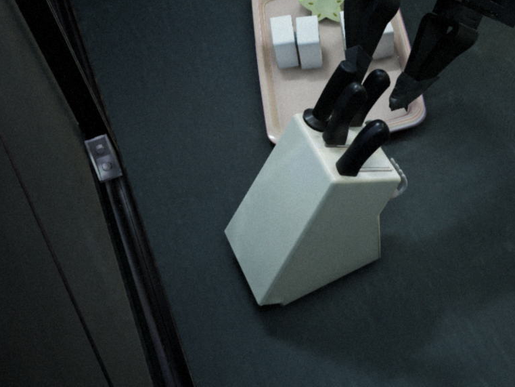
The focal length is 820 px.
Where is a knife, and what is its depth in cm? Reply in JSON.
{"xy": [355, 156], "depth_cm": 55.7}
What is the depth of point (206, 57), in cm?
83.1
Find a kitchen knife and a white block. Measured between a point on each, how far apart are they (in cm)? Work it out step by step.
Kitchen knife: pixel (358, 92), depth ≈ 56.5 cm
White block: pixel (304, 49), depth ≈ 78.5 cm
Difference in the image plane ≈ 6.8 cm
Depth difference = 78.5 − 56.5 = 22.0 cm
Straight-line distance = √(difference in the image plane² + depth difference²) = √(6.8² + 22.0²) = 23.0 cm
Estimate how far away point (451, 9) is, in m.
0.608
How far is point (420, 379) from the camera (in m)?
0.616
